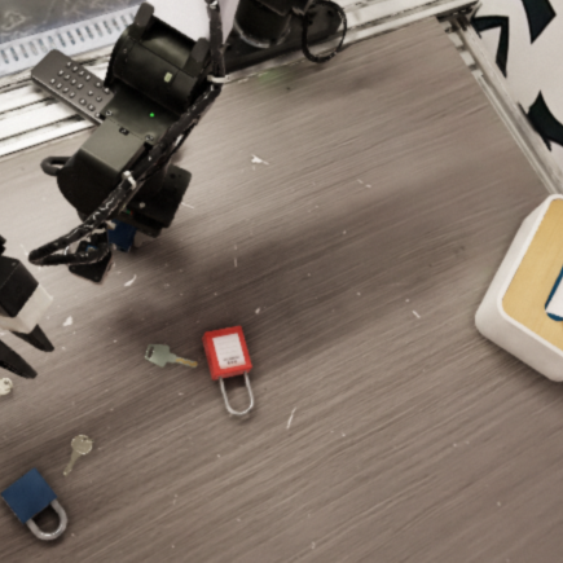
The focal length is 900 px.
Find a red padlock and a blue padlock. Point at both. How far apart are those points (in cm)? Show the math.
Red padlock: at (227, 359), depth ≈ 89.6 cm
Blue padlock: at (31, 485), depth ≈ 81.3 cm
Gap in the image plane ≈ 20.1 cm
Depth gap = 89.6 − 81.3 = 8.3 cm
Straight-line distance = √(gap in the image plane² + depth gap²) = √(20.1² + 8.3²) = 21.7 cm
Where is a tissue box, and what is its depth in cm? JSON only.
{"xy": [557, 359], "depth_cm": 95.1}
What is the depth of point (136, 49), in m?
0.708
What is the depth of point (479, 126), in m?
1.111
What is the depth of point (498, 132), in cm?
111.4
